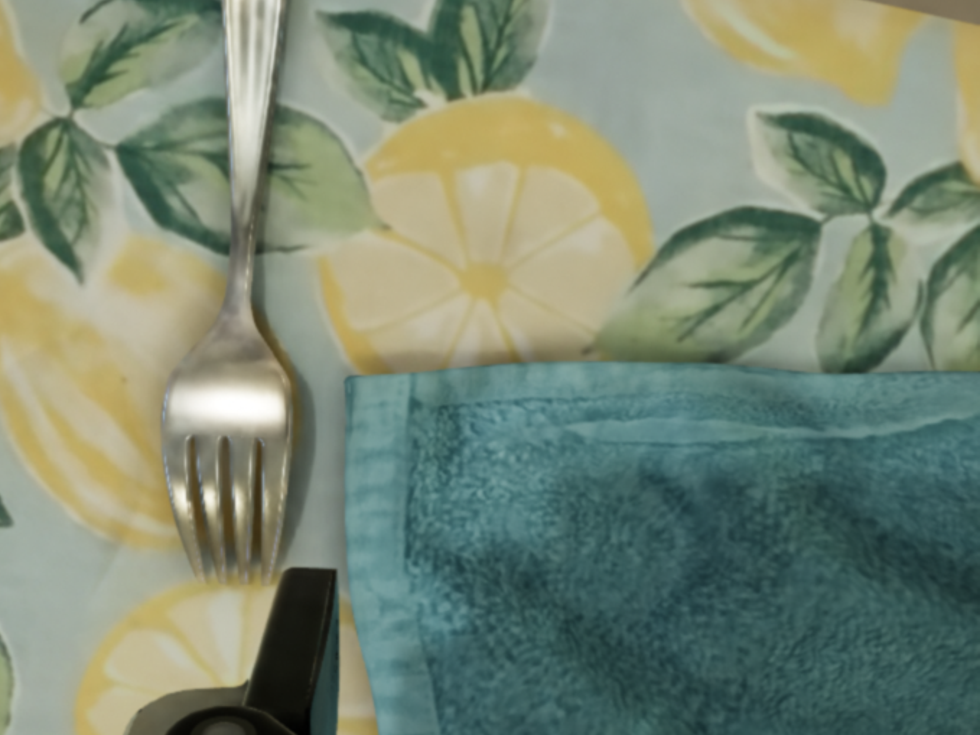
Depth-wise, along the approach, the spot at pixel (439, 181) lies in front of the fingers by 139 millimetres.
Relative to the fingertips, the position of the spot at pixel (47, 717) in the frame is lower.
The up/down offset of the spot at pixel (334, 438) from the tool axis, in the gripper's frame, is 19 millimetres down.
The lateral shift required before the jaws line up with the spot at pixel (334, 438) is 54 millimetres left.
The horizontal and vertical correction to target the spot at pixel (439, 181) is 29 millimetres left and 40 millimetres up.
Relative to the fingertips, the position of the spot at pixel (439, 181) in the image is higher.
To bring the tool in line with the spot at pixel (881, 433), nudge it right.
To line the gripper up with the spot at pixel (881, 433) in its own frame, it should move 72 millimetres right and 14 millimetres down.
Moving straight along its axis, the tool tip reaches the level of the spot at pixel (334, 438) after 123 millimetres.
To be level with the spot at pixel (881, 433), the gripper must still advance 112 millimetres.
